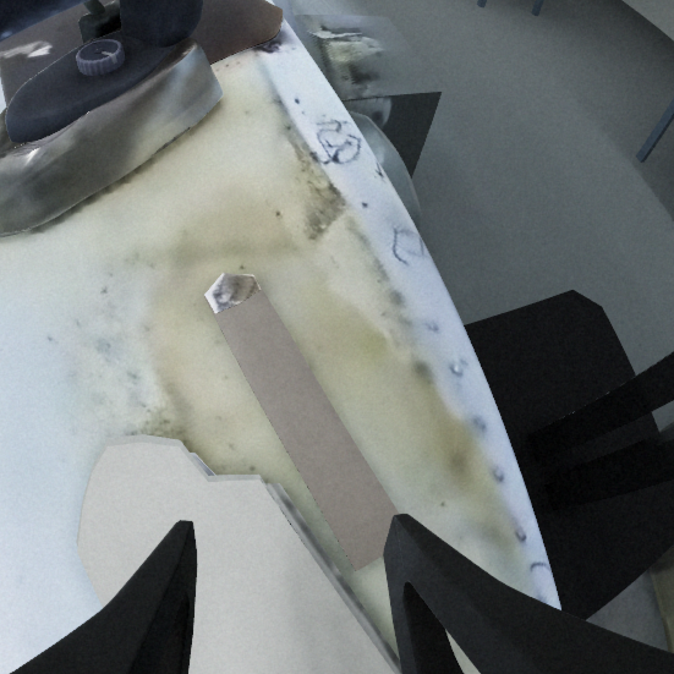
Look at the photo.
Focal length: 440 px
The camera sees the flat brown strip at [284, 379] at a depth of 0.175 m.
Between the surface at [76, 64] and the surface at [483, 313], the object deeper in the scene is the surface at [483, 313].
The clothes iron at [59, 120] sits 0.163 m from the camera.
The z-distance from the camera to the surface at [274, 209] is 0.214 m.
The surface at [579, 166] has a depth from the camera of 1.515 m.
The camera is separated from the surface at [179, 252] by 0.194 m.
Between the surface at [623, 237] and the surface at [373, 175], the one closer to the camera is the surface at [373, 175].
